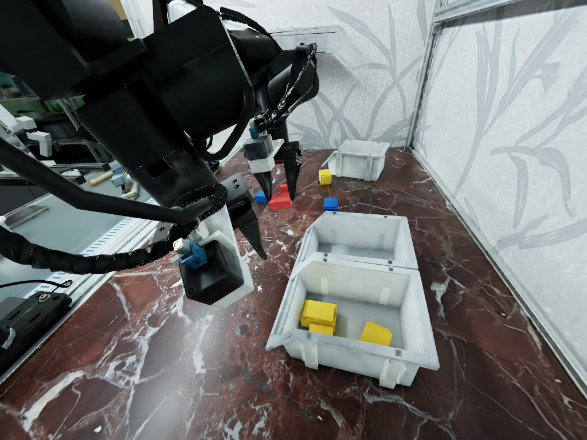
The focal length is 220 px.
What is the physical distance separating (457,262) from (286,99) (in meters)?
0.39

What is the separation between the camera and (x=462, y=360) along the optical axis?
0.909 ft

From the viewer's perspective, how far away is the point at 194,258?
134 mm

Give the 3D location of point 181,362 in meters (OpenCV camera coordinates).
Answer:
(-0.152, 0.193, 0.304)

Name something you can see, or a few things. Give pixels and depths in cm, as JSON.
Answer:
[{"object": "red toy brick", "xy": [281, 200], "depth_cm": 41.9}, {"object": "yellow toy brick", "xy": [309, 315], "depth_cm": 31.4}, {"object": "white storage bin", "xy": [353, 235], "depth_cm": 43.0}]

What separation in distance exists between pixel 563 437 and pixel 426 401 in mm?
118

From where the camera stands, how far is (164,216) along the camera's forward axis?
0.12 metres

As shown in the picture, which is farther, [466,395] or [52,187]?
[466,395]

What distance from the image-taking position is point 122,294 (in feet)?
1.34

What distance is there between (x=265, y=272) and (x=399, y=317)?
0.23 meters

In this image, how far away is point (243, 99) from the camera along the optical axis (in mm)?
160

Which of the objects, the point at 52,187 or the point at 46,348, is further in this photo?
the point at 46,348

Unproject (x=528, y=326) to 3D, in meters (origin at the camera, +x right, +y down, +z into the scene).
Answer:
(0.316, 0.143, 0.301)

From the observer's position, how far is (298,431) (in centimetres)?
23.9

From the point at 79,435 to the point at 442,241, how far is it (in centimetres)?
60.1

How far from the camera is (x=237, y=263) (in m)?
0.17

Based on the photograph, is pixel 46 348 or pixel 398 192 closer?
pixel 46 348

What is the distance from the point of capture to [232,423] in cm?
24.9
